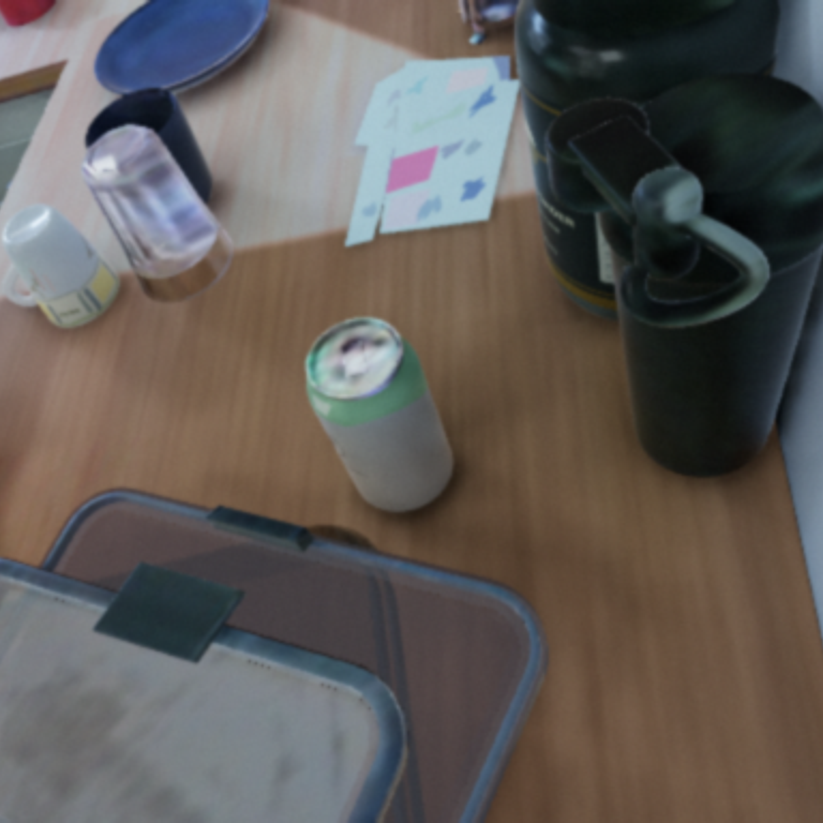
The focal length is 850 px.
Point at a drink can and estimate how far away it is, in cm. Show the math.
Pixel: (382, 395)
Edge pixels: (330, 439), (429, 390)
Size in pixels = sqrt((429 - 330)**2 + (439 - 390)**2) = 110 px
Actual size ~ 6.1 cm
Depth = focal length * actual size / size in pixels = 850 * 6.1 / 110 = 47.1 cm
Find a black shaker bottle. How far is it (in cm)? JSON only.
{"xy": [710, 163], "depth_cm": 32.2}
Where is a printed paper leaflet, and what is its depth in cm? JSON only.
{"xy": [419, 118], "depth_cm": 73.2}
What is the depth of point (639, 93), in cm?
40.1
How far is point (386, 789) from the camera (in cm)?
35.8
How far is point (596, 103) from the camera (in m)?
0.33
